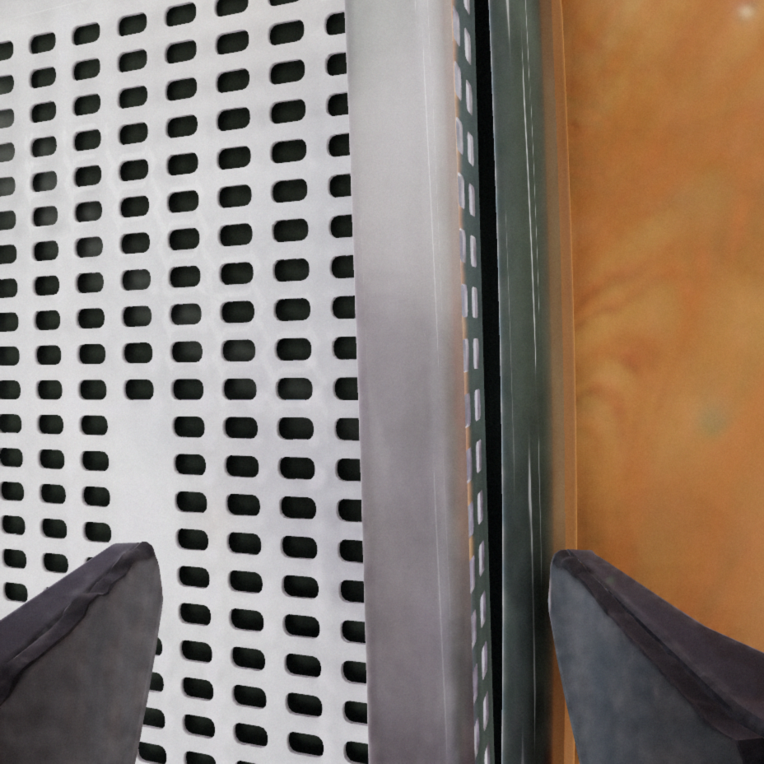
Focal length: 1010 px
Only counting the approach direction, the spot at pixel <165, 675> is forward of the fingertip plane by 4.9 cm.
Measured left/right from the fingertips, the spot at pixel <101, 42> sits 6.5 cm to the left.
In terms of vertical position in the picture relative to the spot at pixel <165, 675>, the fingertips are further up.
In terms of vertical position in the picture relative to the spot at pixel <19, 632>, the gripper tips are further up.
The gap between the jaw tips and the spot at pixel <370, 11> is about 6.9 cm.
